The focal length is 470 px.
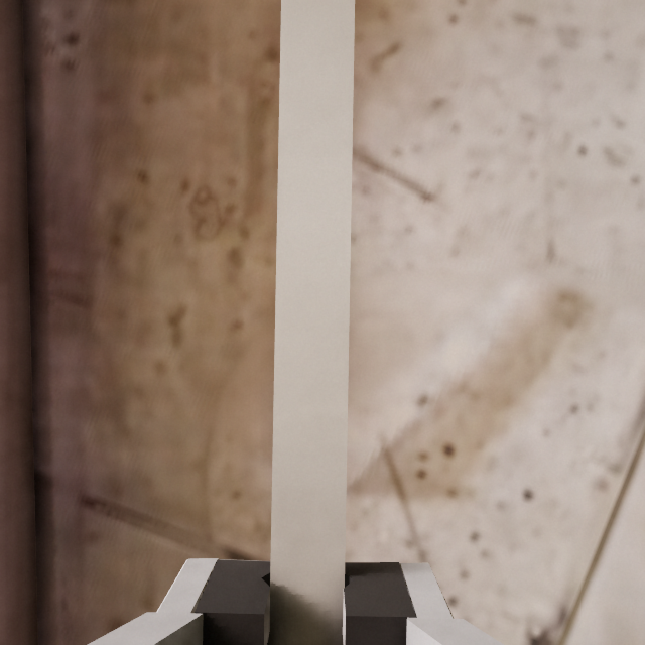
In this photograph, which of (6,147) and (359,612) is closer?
(359,612)

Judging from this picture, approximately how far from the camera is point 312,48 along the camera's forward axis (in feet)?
0.24

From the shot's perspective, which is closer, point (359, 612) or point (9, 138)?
point (359, 612)

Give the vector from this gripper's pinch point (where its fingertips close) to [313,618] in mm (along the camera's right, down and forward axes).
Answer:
(1, -2, -10)

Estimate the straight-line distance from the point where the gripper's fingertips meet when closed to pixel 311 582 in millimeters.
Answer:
13

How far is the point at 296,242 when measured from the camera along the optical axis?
73 mm

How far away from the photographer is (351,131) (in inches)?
2.88

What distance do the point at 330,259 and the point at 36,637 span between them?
0.13 metres

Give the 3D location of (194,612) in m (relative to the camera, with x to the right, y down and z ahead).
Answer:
(-0.017, 0.039, 0.063)

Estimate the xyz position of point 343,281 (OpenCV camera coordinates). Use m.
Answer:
(0.003, -0.006, 0.073)

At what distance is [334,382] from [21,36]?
125 mm

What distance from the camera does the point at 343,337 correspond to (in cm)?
7.3

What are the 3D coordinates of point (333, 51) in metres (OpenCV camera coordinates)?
(0.002, -0.042, 0.073)

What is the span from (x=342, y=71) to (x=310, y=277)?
0.03m

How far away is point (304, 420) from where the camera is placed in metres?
0.07

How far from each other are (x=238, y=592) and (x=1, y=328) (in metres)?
0.09

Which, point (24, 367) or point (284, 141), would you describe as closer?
point (284, 141)

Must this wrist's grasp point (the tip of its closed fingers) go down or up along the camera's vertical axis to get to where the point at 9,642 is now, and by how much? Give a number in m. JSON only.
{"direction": "down", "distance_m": 0.030}

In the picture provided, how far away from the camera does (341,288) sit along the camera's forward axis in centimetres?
7.3

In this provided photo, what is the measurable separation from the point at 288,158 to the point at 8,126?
8.8 centimetres

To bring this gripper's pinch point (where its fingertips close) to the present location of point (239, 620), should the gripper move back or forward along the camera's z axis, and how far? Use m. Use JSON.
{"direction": "back", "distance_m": 0.019}

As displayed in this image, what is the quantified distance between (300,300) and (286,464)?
25mm

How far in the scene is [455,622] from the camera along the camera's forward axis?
62 millimetres

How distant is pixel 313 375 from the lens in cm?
7.3

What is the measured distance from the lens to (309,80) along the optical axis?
0.07 m
